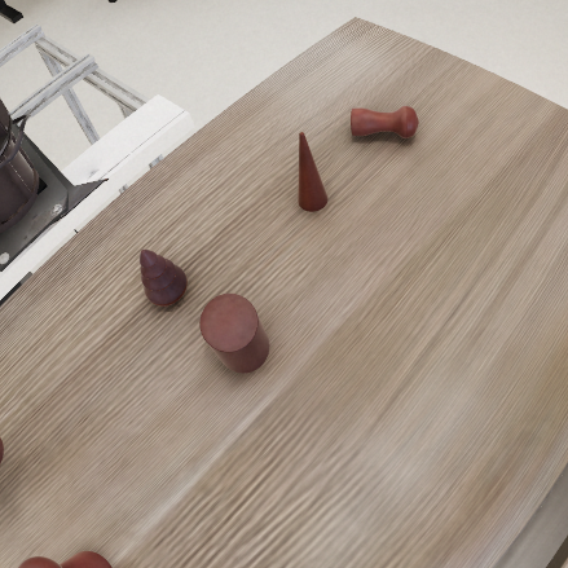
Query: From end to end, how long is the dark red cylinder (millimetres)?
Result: 55mm
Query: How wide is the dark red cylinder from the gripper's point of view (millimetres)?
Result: 35mm
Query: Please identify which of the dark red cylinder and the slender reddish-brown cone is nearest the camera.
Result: The dark red cylinder
